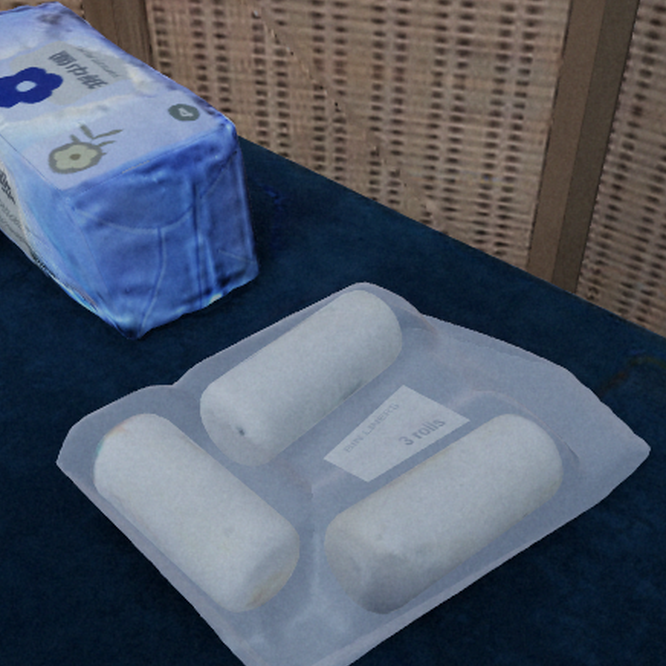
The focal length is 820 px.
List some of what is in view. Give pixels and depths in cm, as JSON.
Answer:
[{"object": "translucent white package", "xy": [330, 407], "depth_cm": 35.7}, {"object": "light blue tissue pack", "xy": [45, 133], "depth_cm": 43.4}]

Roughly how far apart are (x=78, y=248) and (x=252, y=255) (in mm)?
108

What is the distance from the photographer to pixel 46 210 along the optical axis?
1.388 ft

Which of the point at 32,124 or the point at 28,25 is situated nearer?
the point at 32,124

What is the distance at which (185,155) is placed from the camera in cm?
43.8

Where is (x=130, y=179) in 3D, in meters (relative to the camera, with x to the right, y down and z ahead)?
(-0.100, -0.074, 0.416)

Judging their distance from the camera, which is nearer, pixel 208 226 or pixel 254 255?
pixel 208 226

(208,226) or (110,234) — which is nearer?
(110,234)

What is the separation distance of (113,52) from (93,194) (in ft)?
0.480

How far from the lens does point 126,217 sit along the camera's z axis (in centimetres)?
42.0

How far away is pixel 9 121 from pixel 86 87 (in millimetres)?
49

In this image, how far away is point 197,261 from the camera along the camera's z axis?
45.9 centimetres

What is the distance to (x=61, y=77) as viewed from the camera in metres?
0.475

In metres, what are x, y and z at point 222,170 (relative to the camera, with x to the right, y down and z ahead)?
(-0.061, -0.086, 0.456)

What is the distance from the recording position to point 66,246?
43.0cm

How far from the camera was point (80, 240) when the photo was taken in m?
0.415

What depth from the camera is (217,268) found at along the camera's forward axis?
47.1 centimetres

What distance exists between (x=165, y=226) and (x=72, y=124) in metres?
0.070
